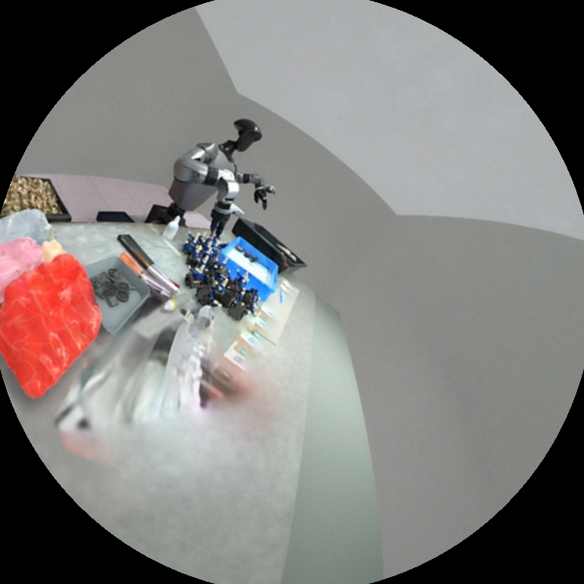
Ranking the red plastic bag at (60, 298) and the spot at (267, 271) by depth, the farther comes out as the spot at (267, 271).
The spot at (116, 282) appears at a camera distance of 29 cm.
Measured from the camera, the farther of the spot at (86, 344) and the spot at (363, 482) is the spot at (363, 482).
